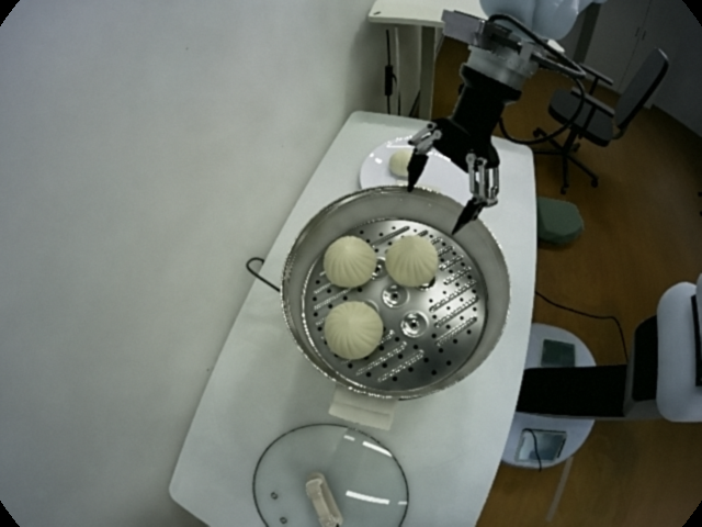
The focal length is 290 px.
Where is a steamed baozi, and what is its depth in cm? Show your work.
Location: (351, 271)
Opposite edges: (323, 261), (376, 261)
Size in the image = 376 - 323 = 53 px
Physical size: about 7.5 cm
Distance from the camera = focal length * physical size / size in the image = 290 * 7.5 / 53 = 41.0 cm
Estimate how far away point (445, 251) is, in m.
0.442
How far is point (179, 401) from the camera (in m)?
0.458
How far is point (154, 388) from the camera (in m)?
0.391
